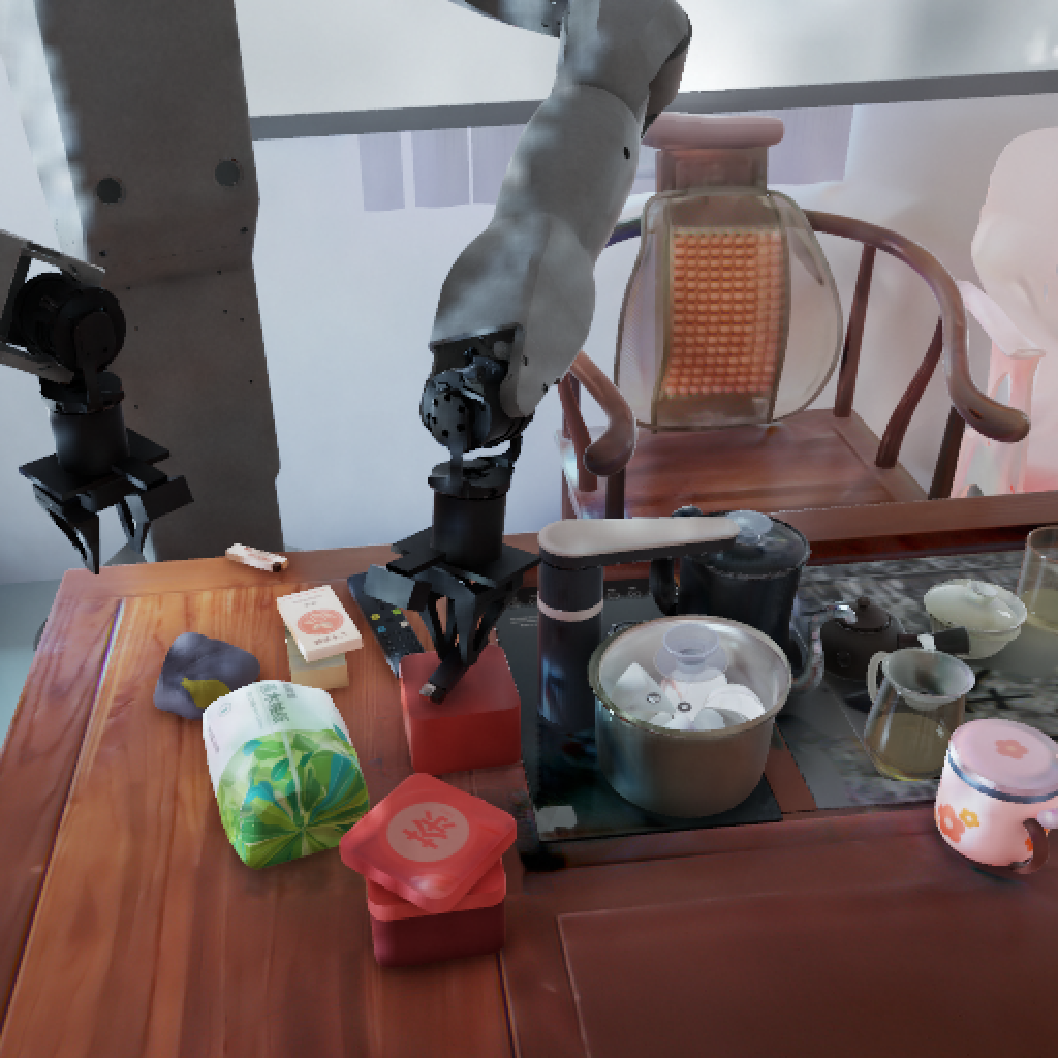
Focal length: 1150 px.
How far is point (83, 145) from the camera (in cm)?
109.4
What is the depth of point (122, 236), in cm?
116.0
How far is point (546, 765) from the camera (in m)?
1.010
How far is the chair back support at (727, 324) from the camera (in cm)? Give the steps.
Physical size ~ 40.6 cm
Opposite edges: (725, 196), (730, 427)
Apparent size = sqrt((730 - 725)**2 + (427 - 196)**2) = 231 px
Distance from the camera = focal length * physical size / apparent size = 1150 * 40.6 / 231 = 202.1 cm
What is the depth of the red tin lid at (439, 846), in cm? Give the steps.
Physical size ~ 9.5 cm
Opposite edges: (372, 808), (485, 872)
Apparent size = sqrt((485 - 372)**2 + (872 - 808)**2) = 130 px
Distance from the camera = focal length * physical size / apparent size = 1150 * 9.5 / 130 = 84.0 cm
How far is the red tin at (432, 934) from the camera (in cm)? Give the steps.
Physical size ~ 9.1 cm
Opposite edges: (374, 941), (505, 927)
Apparent size = sqrt((505 - 374)**2 + (941 - 927)**2) = 132 px
Distance from the camera = focal length * physical size / apparent size = 1150 * 9.1 / 132 = 79.3 cm
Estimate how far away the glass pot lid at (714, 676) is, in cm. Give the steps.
Physical size ~ 15.5 cm
Opposite edges: (597, 676), (790, 676)
Apparent size = 790 - 597 = 193 px
Distance from the camera = focal length * physical size / apparent size = 1150 * 15.5 / 193 = 92.4 cm
